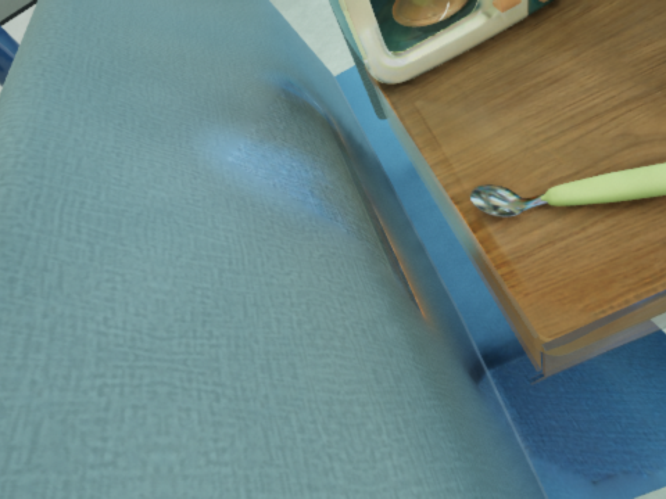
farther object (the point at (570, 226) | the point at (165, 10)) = point at (165, 10)
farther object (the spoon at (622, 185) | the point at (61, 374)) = spoon at (622, 185)
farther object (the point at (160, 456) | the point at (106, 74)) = point at (106, 74)
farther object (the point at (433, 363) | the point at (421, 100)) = point at (421, 100)
